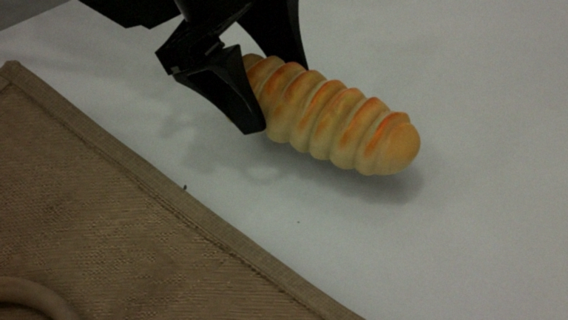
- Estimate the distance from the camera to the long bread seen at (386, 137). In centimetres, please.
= 64.9
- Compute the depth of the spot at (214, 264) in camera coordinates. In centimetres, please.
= 56.1
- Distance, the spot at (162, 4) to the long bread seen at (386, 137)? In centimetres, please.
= 20.5
